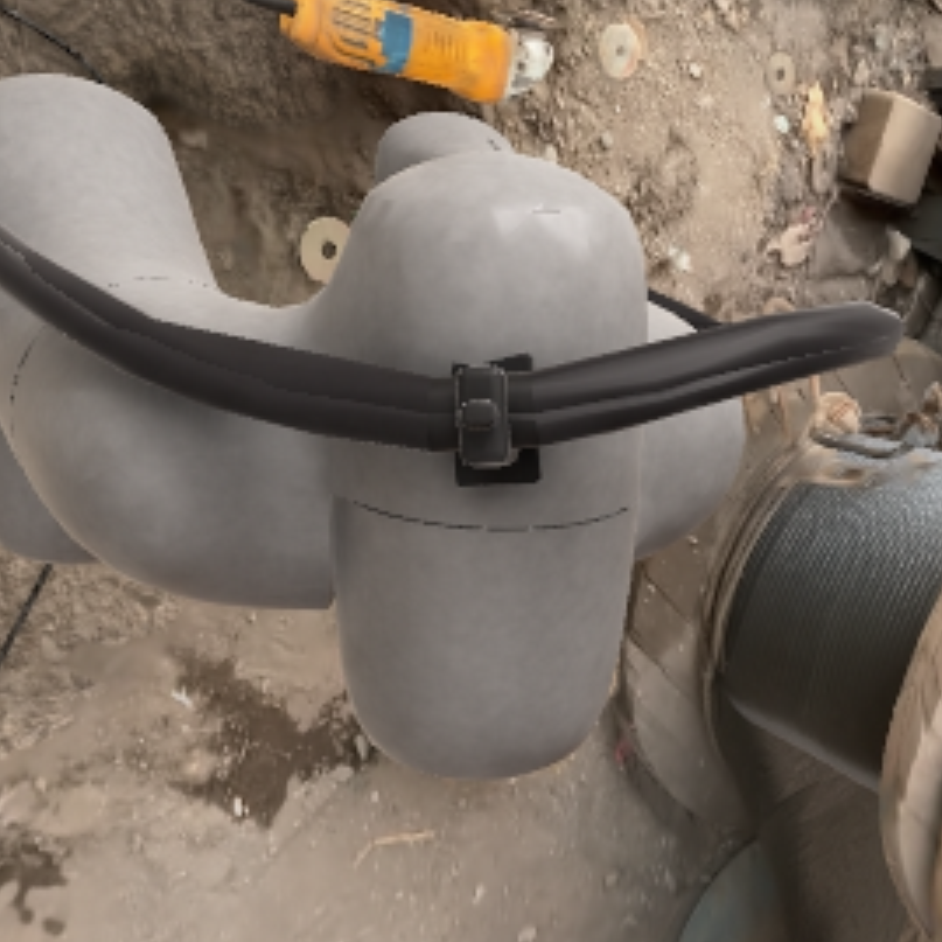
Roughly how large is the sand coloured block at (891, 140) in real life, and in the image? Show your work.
Actual size ≈ 12.8 cm
Opposite edges: (873, 195), (906, 98)
Size in the image = √((906 − 873)² + (195 − 98)²) = 102 px
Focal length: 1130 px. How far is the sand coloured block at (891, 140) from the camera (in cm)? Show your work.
Distance = focal length × actual size ÷ size in the image = 1130 × 12.8 ÷ 102 = 141.8 cm
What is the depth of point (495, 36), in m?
1.043
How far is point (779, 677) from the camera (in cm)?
141.7
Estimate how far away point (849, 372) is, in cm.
157.5
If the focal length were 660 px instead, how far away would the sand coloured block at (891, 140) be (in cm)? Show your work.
Distance = focal length × actual size ÷ size in the image = 660 × 12.8 ÷ 102 = 82.8 cm
